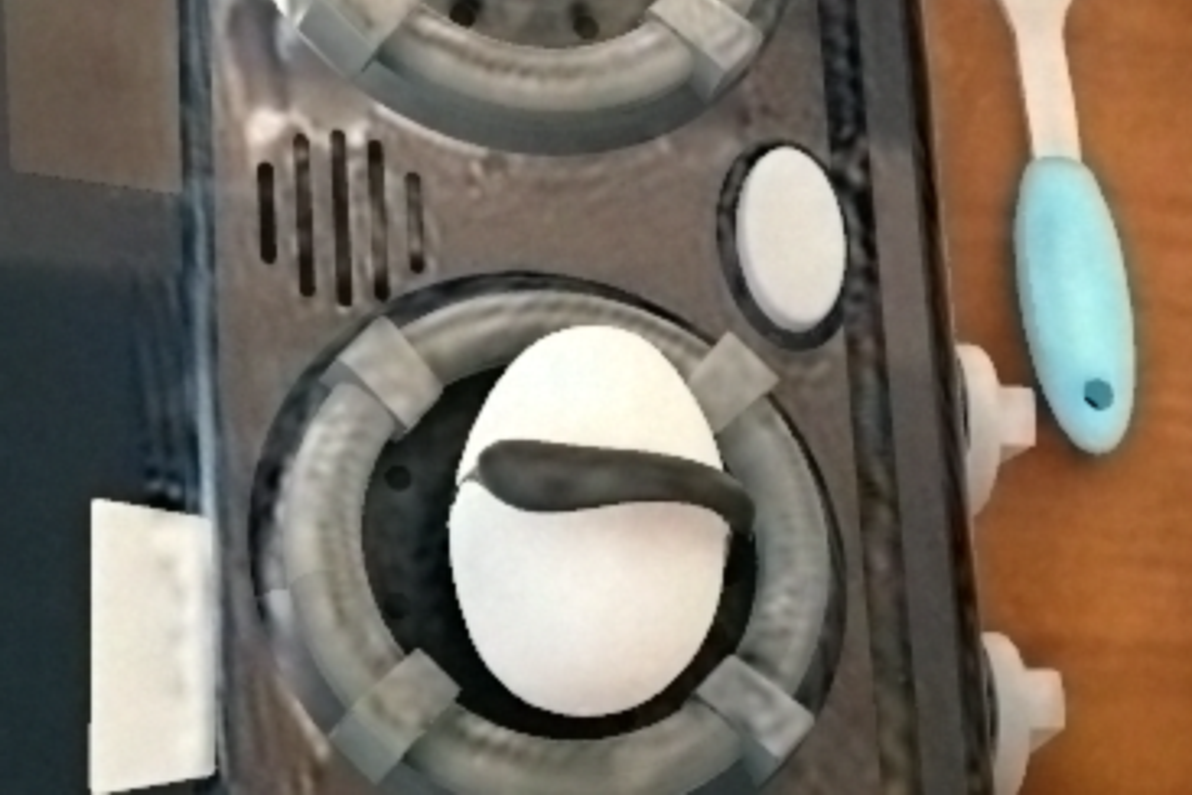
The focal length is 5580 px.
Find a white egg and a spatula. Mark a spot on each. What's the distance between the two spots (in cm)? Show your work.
White egg: at (613, 467), depth ≈ 76.7 cm
Spatula: at (1063, 236), depth ≈ 91.3 cm
Gap in the image plane ≈ 6.1 cm
Depth gap = 91.3 − 76.7 = 14.6 cm
Total distance = √(gap in the image plane² + depth gap²) = √(6.1² + 14.6²) = 15.8 cm
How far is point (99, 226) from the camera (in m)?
0.807
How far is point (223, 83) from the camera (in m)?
0.829
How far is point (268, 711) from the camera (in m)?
0.785
